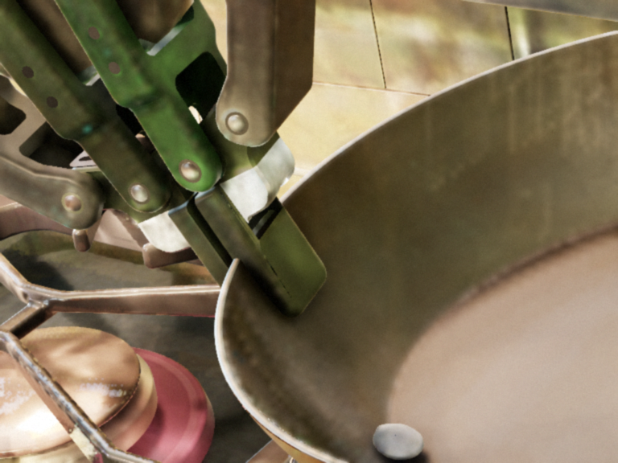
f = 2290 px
> Say how far the grate located at (15, 326) is from the spot at pixel (224, 161). In cm, please. Just the number.
22.5
> Say how far the spot at pixel (440, 25) is from the spot at pixel (306, 157). In cm, please. Just the number.
10.4
> Say how far the spot at pixel (269, 165) is from the spot at pixel (310, 51). In cm, please. Just the number.
2.9
> Say how far the spot at pixel (257, 6) is from the spot at pixel (480, 66). In cm, please. Just the number.
34.4
> What's the camera depth reading for the grate located at (15, 326)? In cm, please. Just the number.
73.9
> distance from camera to the spot at pixel (306, 157)? In cm, please. Just the number.
91.8
